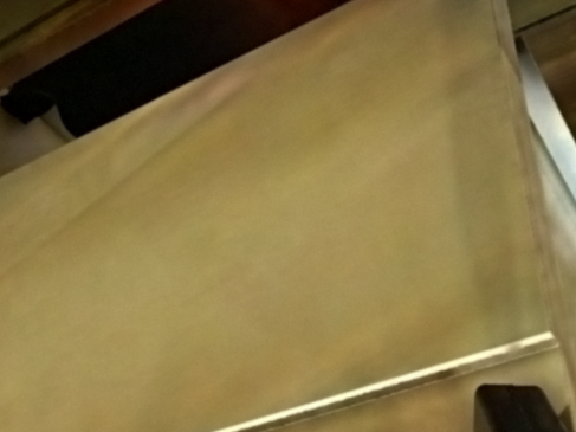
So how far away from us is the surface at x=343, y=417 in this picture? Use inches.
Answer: I'd say 8.2 inches.
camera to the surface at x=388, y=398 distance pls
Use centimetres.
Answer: 20.4 centimetres or so.
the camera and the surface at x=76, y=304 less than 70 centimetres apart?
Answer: yes
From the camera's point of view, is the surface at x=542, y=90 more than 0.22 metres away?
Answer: yes
